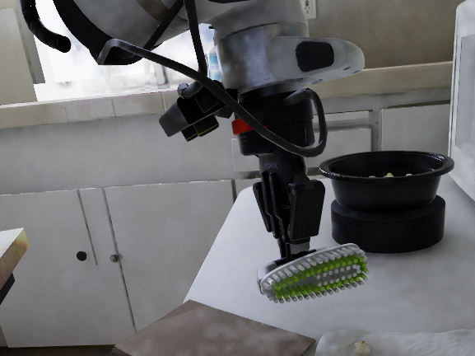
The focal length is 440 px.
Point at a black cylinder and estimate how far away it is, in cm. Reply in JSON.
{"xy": [391, 231], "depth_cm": 55.9}
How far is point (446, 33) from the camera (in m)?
1.661
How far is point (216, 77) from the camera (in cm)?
147.6
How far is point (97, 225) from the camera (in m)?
1.524
